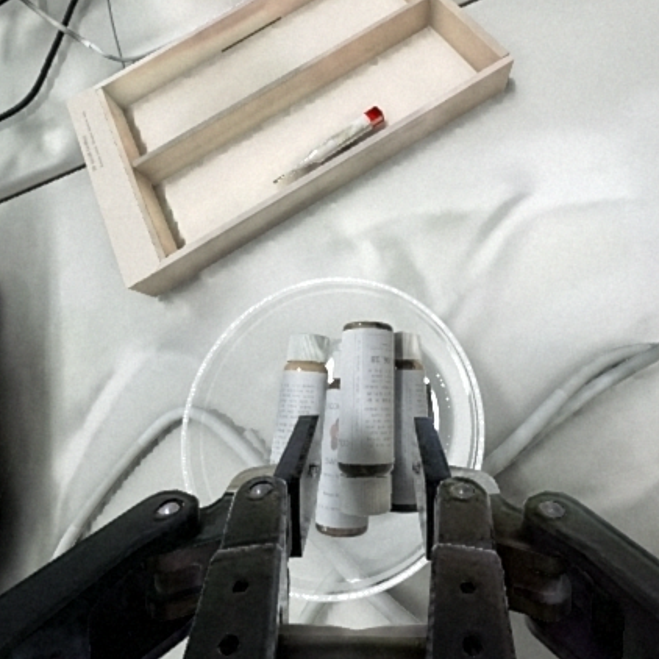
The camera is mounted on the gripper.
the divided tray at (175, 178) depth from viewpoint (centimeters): 31
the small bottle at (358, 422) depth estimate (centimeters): 17
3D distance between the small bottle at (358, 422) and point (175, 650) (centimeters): 17
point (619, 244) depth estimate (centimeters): 21
